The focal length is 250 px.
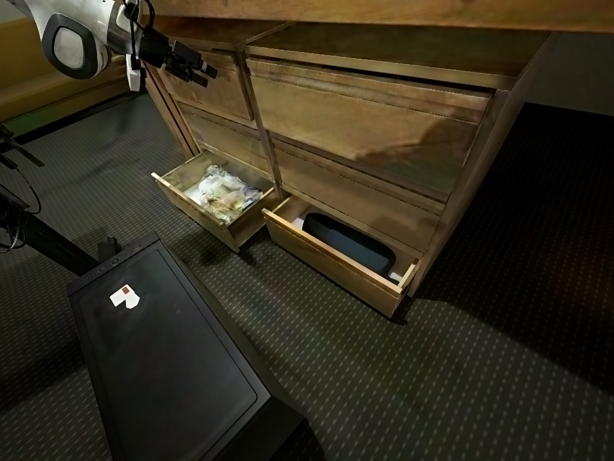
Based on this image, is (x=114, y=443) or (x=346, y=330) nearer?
(x=114, y=443)

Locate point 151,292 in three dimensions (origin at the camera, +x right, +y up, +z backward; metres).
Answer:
(-0.354, -0.141, -0.566)

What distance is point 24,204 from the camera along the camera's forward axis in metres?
0.68

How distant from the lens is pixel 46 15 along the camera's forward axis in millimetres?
481

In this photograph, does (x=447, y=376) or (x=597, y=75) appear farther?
(x=597, y=75)

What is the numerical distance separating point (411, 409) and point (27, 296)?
1713 mm

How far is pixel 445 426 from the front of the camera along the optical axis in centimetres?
70.7

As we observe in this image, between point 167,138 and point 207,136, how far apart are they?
1063 millimetres

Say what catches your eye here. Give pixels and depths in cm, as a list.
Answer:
- computer (183, 400): 42.1 cm
- drawer (370, 200): 75.6 cm

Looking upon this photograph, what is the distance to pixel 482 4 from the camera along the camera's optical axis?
302 mm

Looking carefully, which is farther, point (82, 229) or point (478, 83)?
point (82, 229)

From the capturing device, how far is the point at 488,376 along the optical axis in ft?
2.52

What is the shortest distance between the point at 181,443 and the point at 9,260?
1.74 meters

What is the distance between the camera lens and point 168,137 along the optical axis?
2.07 metres

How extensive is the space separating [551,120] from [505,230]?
3.418 ft

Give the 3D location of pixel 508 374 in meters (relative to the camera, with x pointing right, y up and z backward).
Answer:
(0.619, -0.442, -0.766)

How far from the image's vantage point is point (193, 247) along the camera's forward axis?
1.26 m

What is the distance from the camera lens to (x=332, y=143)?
0.68m
